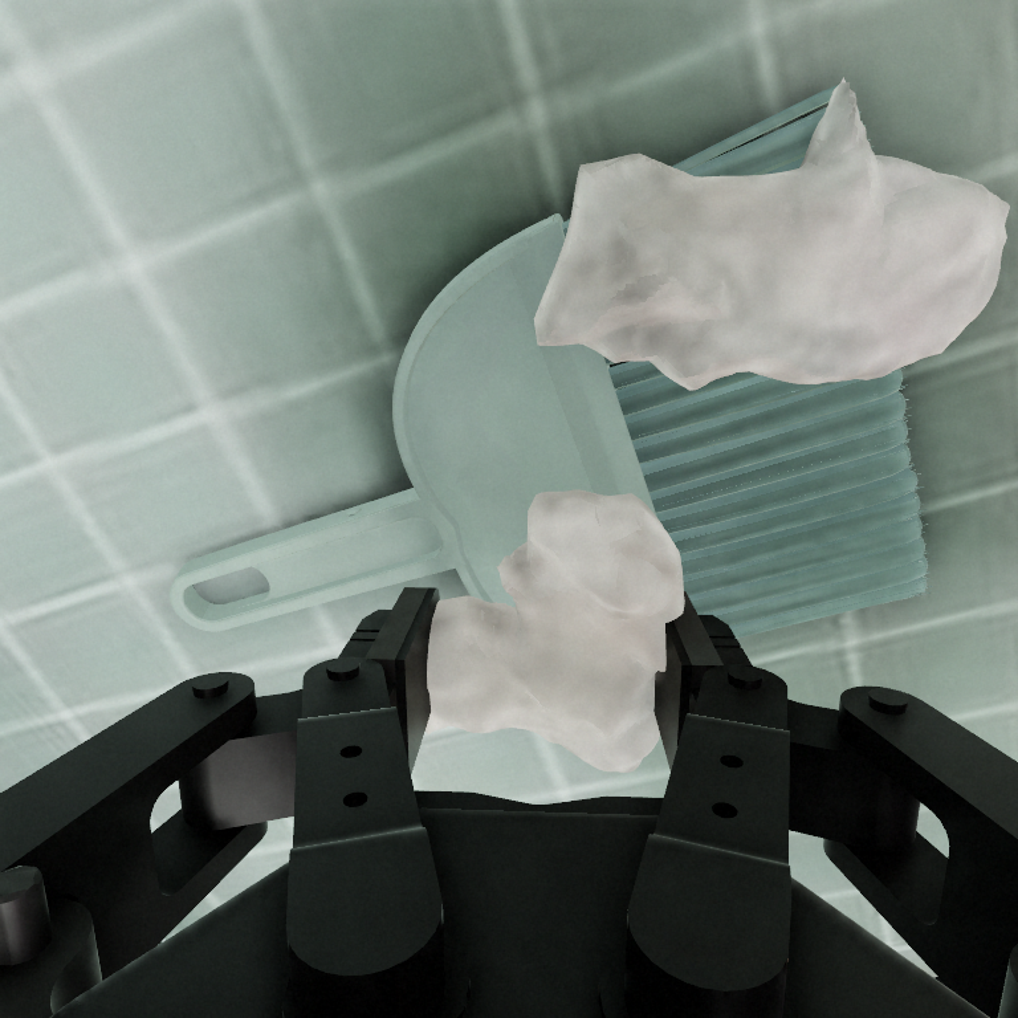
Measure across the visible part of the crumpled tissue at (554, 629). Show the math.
Real span ≈ 5.0 cm
Edge pixels: (535, 732), (581, 490)
Apparent span = √((581 − 535)² + (732 − 490)²) = 246 px
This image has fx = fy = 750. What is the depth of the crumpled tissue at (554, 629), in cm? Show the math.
Depth = focal length × real span / apparent span = 750 × 5.0 / 246 = 15.2 cm
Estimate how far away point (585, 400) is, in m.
0.171
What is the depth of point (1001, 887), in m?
0.080
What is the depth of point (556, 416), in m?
0.178
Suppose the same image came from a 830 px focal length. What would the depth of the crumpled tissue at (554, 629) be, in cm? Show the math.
Depth = focal length × real span / apparent span = 830 × 5.0 / 246 = 16.9 cm
